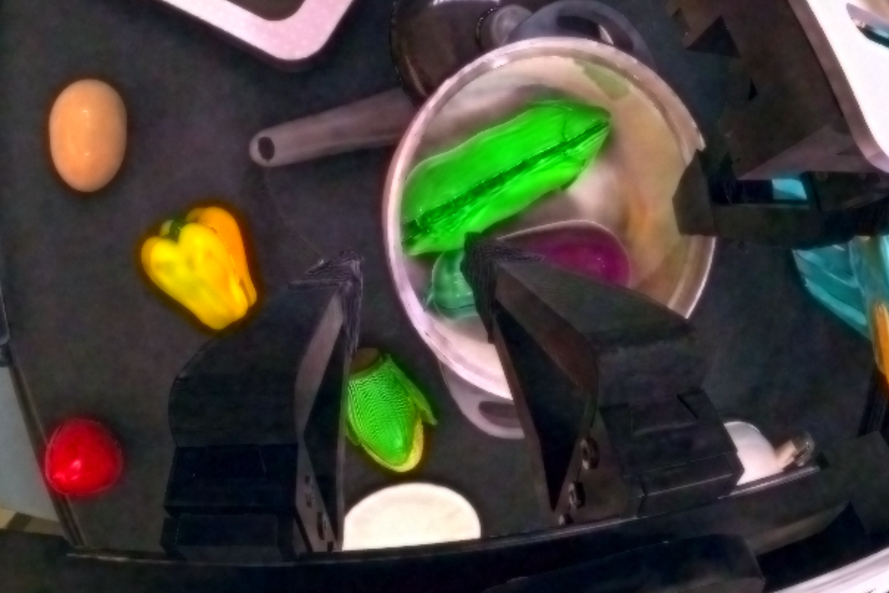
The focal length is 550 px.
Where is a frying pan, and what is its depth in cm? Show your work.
Pixel: (332, 136)
Edge pixels: (327, 110), (340, 153)
Size in the image = √((340 − 327)² + (153 − 110)²) = 45 px
Physical size ≈ 2.2 cm
Depth = focal length × physical size ÷ size in the image = 550 × 2.2 ÷ 45 = 26.9 cm
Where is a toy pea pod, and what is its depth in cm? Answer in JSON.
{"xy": [553, 127], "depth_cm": 18.3}
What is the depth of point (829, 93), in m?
0.053
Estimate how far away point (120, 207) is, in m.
0.276
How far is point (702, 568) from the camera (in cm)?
4.6
